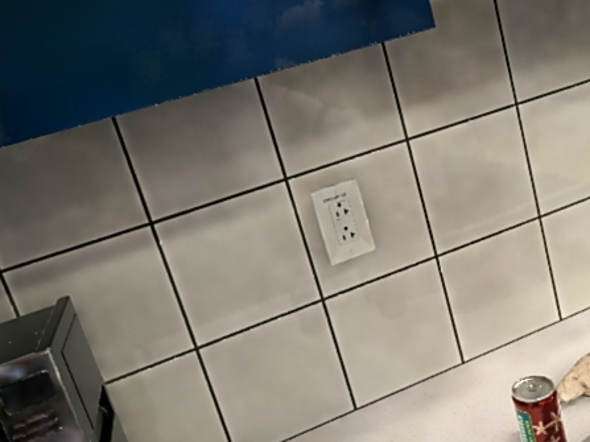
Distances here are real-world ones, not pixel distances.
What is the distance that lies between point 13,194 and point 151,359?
0.299 m

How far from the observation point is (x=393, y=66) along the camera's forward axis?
0.964 metres

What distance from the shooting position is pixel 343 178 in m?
0.982

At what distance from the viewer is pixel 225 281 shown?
975 mm

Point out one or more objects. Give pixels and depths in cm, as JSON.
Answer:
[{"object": "red can", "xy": [551, 441], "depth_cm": 78.1}]

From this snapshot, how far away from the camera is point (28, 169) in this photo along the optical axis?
889mm

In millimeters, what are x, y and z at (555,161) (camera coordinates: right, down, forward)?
(449, -102, 1056)

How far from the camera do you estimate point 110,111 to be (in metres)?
0.544

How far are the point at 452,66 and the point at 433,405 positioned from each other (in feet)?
1.764

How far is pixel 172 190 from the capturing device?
93.3 cm

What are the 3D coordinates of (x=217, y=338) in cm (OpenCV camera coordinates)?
(-11.2, 17.5, 99.0)

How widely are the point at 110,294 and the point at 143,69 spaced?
48.1 centimetres

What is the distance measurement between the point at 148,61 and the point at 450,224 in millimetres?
637

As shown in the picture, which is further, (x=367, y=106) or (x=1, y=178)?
(x=367, y=106)

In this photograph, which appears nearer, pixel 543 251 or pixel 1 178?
pixel 1 178

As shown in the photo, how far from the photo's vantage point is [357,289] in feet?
3.356

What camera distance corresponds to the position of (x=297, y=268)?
0.995 meters

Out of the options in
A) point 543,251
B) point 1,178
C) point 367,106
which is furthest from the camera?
point 543,251
